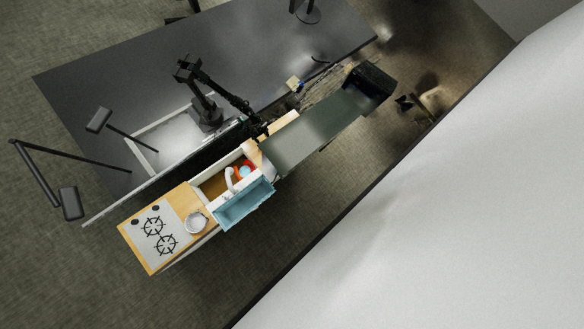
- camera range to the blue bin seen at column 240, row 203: 82 centimetres
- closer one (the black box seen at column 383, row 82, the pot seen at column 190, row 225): the pot
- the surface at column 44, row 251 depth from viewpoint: 113 centimetres
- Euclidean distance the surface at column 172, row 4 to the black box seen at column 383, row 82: 218 centimetres
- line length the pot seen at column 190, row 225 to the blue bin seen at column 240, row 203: 25 centimetres
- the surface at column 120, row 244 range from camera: 121 centimetres
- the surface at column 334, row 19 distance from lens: 132 centimetres
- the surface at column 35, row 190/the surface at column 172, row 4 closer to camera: the surface at column 35, row 190
